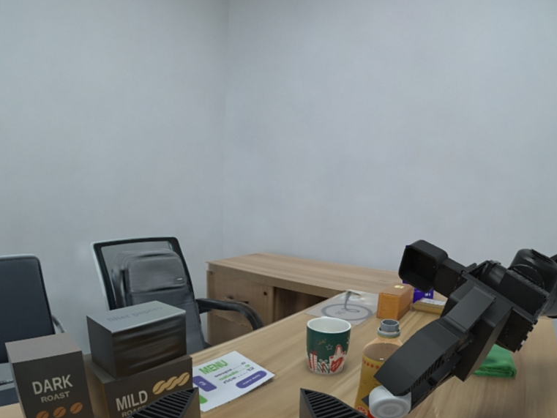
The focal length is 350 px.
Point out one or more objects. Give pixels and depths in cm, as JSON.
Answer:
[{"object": "green patterned mug", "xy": [327, 337], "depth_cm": 62.3}, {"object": "dark brown box", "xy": [52, 386], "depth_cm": 33.1}, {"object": "white printed sheet", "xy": [246, 374], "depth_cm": 61.6}, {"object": "visitor chair", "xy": [12, 314], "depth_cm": 103.8}, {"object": "orange box", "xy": [399, 295], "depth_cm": 92.2}]

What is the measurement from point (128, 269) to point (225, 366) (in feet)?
2.477

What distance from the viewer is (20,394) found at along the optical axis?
11.68 inches

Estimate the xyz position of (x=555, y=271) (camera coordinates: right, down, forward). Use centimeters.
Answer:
(36.7, 8.1, 35.3)

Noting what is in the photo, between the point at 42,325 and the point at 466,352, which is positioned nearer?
the point at 466,352

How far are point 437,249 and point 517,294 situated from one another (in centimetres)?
11.2

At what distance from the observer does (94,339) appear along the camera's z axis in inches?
16.81

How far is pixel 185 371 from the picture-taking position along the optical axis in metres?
0.487

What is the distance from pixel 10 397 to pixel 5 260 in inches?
21.70

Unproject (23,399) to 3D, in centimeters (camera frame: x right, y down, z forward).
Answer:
(-30.9, 23.6, 29.9)

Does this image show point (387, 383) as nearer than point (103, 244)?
Yes

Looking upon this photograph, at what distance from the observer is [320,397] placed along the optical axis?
5.86 inches

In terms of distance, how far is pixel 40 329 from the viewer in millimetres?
1113

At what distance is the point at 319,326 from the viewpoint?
707 millimetres

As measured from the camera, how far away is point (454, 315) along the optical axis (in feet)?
0.813

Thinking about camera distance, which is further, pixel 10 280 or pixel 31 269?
pixel 31 269

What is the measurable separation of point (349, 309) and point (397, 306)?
0.557 feet

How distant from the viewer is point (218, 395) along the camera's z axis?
543 mm
